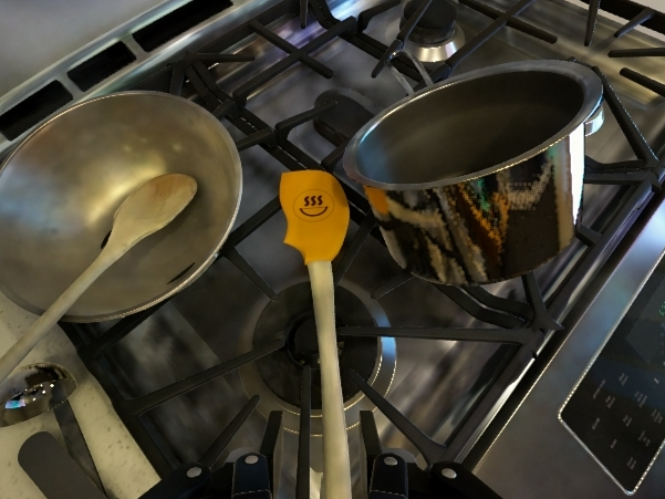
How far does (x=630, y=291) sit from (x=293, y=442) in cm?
33.2

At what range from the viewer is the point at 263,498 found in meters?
0.100

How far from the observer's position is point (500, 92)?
0.299 m

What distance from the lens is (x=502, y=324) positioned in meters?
0.296

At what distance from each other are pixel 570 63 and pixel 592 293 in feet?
0.629

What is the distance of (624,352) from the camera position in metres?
0.303

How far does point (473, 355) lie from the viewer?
0.332 metres

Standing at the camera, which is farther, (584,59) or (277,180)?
(584,59)

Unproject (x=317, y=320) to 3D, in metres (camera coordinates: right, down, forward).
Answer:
(-0.013, 0.057, 0.281)

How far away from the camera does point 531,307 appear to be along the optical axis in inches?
11.54

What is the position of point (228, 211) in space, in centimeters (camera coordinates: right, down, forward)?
(-9.2, -3.3, 31.1)

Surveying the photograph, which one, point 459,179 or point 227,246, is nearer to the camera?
point 459,179

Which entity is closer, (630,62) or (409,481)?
(409,481)

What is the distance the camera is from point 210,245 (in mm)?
317

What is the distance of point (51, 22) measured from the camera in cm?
40.7

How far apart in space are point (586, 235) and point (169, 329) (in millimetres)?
413

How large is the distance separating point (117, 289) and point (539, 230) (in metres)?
0.329
